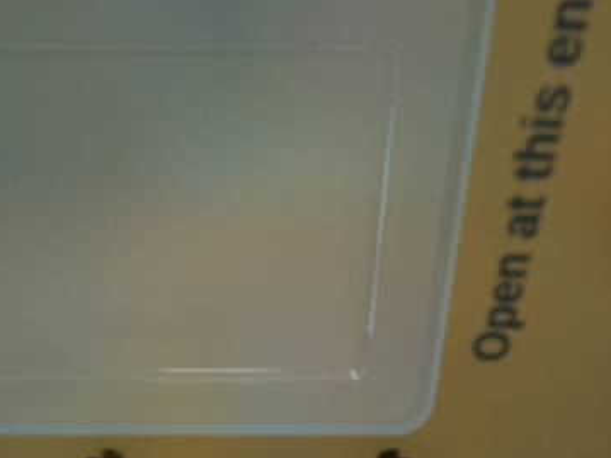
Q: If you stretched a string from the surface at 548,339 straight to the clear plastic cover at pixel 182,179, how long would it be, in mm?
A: ~108 millimetres
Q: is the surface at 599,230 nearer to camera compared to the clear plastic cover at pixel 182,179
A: Nope
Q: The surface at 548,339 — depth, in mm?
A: ~157 millimetres
